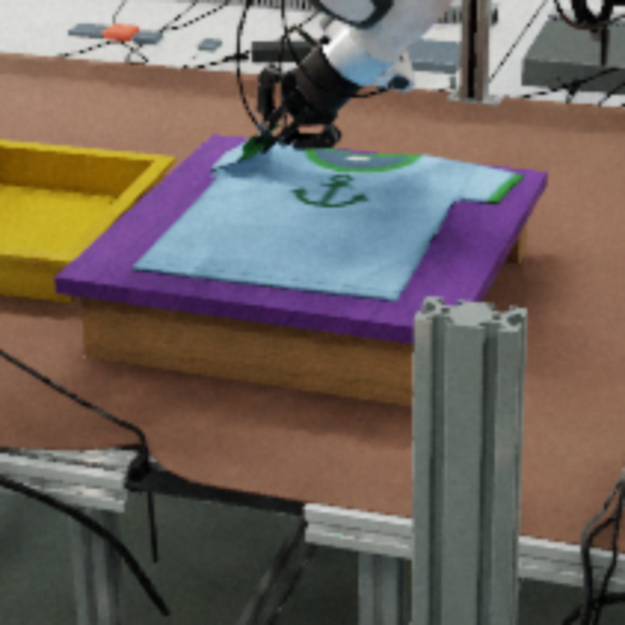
[request] point [161, 211] further from lens than point [605, 546]
[reply] yes
[request] point [22, 173] further from lens than the low rectangular platform near [374, 356]
[reply] yes
[request] point [238, 525] further from lens than point [1, 149]
[reply] yes
